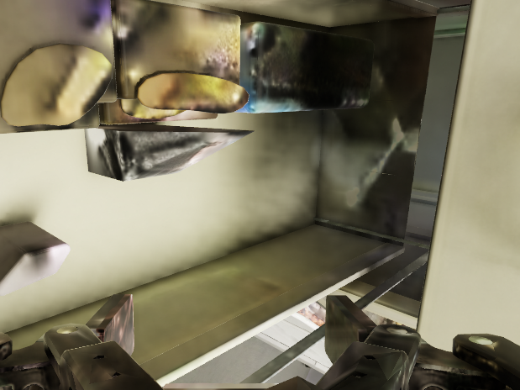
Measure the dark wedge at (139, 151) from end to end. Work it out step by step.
Real size ≈ 13.6 cm
Opposite edges: (86, 154), (224, 147)
Apparent size = √((224 - 86)² + (154 - 147)²) = 138 px
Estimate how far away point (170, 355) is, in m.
0.368
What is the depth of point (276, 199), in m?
0.647
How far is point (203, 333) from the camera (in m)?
0.402
